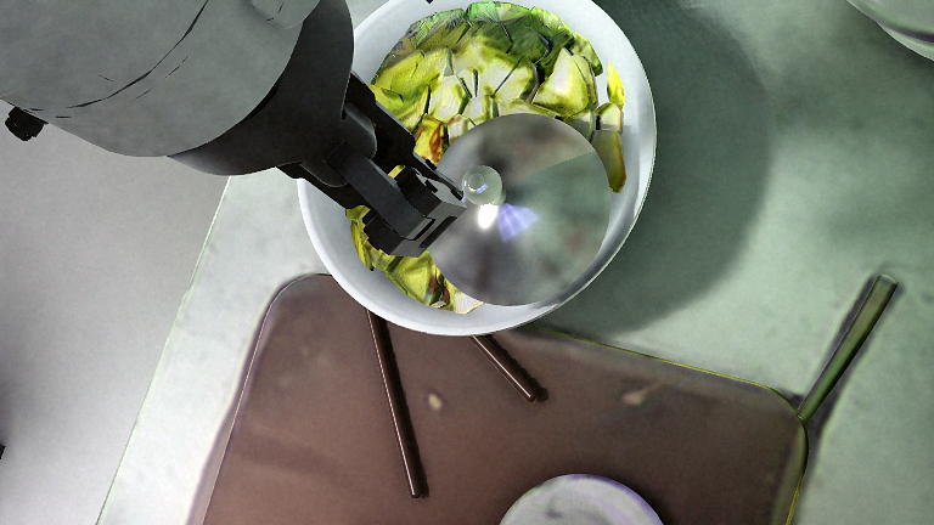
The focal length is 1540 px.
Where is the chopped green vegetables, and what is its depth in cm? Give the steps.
Pixel: (485, 34)
Endpoints: (452, 54), (505, 31)
Size in the image = √((505 - 452)² + (54 - 31)²) = 58 px
Actual size ≈ 2.7 cm
Distance = focal length · actual size / size in the image = 1540 · 2.7 / 58 = 71.7 cm
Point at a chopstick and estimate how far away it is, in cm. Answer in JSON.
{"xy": [530, 390], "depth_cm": 72.3}
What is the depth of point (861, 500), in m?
0.67
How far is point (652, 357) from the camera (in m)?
0.71
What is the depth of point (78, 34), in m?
0.36
